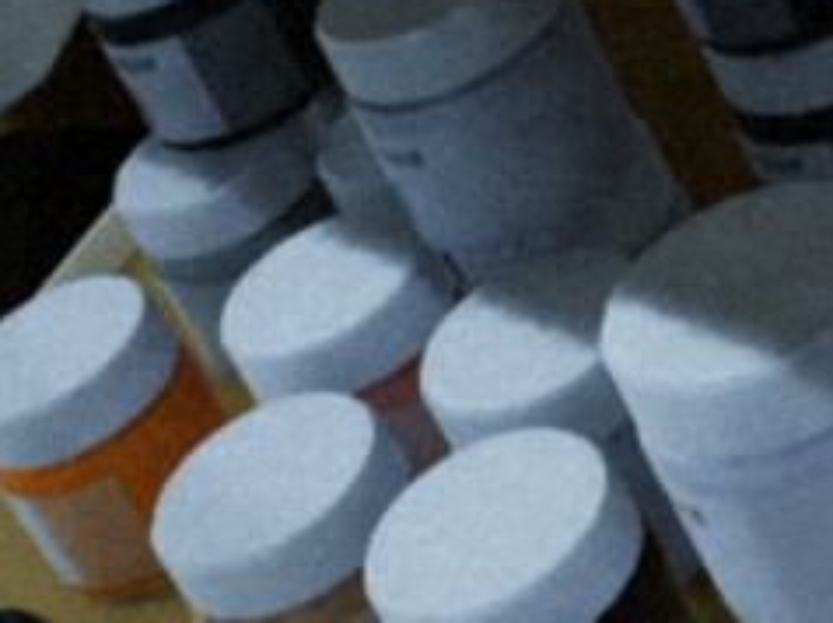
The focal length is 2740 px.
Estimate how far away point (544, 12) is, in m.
0.51
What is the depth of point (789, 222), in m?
0.40
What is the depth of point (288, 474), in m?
0.49
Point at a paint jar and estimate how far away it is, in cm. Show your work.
Pixel: (477, 169)
Endpoints: (397, 192), (615, 79)
Span in pixels = √((615 - 397)² + (192 - 79)²) = 246 px
Actual span ≈ 4.7 cm
Distance = focal length × actual span / span in pixels = 2740 × 4.7 / 246 = 52.3 cm
